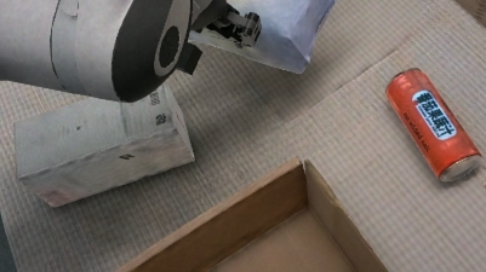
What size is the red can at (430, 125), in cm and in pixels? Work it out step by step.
Actual size ≈ 15.2 cm
Edges: (395, 75), (465, 175)
Size in the image = sqrt((465 - 395)^2 + (175 - 75)^2) = 122 px
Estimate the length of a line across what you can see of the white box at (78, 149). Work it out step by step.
Actual size ≈ 21.3 cm
Edges: (15, 171), (182, 115)
Size in the image = sqrt((182 - 15)^2 + (171 - 115)^2) = 176 px
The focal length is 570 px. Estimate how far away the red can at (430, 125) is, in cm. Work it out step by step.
Depth = focal length * actual size / size in the image = 570 * 15.2 / 122 = 71.0 cm
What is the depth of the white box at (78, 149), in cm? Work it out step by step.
Depth = focal length * actual size / size in the image = 570 * 21.3 / 176 = 69.0 cm
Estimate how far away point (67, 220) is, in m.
0.759
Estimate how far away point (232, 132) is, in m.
0.796
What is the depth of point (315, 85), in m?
0.818
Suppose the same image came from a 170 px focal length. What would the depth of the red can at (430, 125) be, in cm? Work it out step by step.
Depth = focal length * actual size / size in the image = 170 * 15.2 / 122 = 21.2 cm
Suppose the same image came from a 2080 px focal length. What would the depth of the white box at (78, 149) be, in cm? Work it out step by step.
Depth = focal length * actual size / size in the image = 2080 * 21.3 / 176 = 251.7 cm
